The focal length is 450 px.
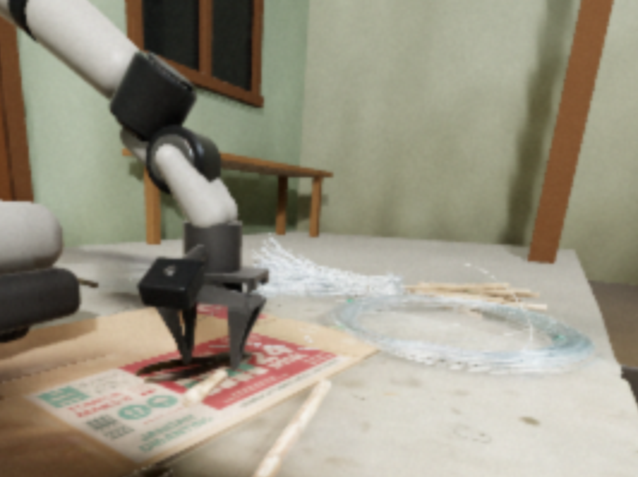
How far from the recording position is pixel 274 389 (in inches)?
18.43

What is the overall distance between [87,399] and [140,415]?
0.231ft

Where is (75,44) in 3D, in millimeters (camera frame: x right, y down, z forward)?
(-229, -165, 427)

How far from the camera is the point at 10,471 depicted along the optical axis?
267 mm

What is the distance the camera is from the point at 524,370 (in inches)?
23.73

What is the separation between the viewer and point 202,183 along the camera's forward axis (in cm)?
40.5

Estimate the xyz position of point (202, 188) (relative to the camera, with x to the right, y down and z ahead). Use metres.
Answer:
(-0.110, -0.035, 0.403)

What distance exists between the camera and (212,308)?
83.8 centimetres

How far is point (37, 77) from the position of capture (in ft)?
5.72

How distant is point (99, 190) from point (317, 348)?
1735 millimetres

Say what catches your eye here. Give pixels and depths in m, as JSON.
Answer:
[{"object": "silver wire coil", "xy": [564, 348], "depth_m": 0.680}, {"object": "long light wooden stick", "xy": [274, 466], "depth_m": 0.311}]

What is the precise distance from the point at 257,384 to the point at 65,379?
0.21 m

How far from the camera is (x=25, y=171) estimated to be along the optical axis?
1.63m

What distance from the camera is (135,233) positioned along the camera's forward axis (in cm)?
219.1
